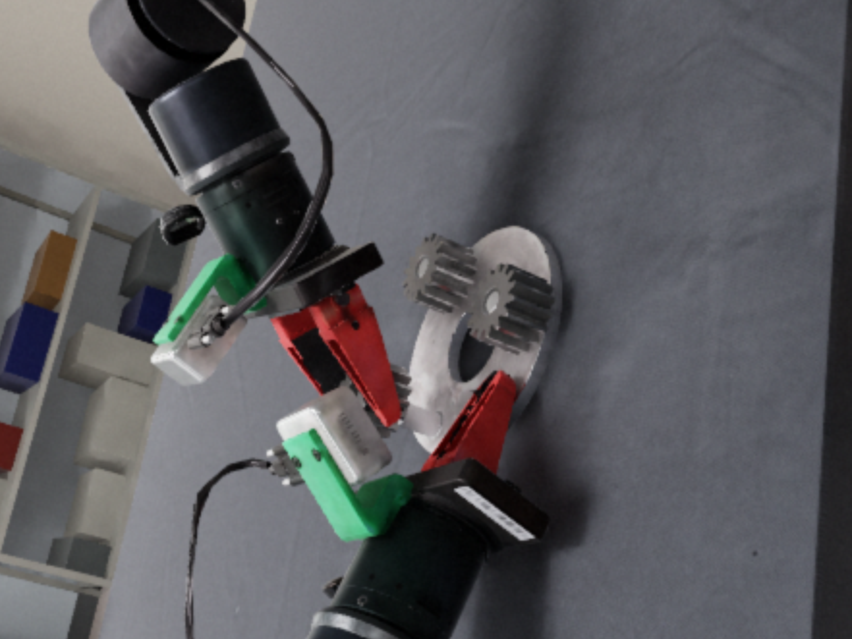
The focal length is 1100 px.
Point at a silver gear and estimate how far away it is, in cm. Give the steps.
Pixel: (456, 273)
Endpoints: (426, 306), (454, 241)
Size in pixels = √((454 − 426)² + (306 − 241)²) = 71 px
Actual size ≈ 4.2 cm
Depth = focal length × actual size / size in pixels = 1100 × 4.2 / 71 = 65.1 cm
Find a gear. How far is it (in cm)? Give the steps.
Pixel: (526, 307)
Endpoints: (496, 347), (526, 270)
Size in pixels = √((526 − 496)² + (347 − 270)²) = 83 px
Actual size ≈ 4.2 cm
Depth = focal length × actual size / size in pixels = 1100 × 4.2 / 83 = 55.7 cm
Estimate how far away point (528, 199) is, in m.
0.64
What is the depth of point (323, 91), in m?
1.03
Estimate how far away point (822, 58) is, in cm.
45.7
